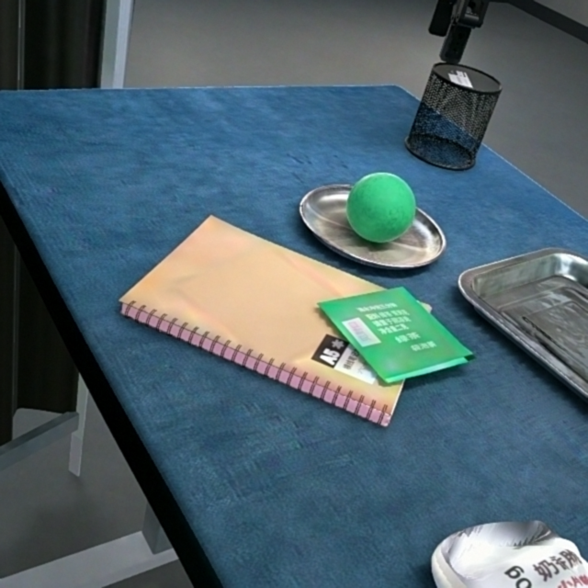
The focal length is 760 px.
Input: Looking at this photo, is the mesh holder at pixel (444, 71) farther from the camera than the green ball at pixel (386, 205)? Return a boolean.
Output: True
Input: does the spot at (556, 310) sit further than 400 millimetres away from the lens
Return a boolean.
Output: True
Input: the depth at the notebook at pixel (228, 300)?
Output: 561 millimetres.
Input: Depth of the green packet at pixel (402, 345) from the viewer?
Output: 552 millimetres.
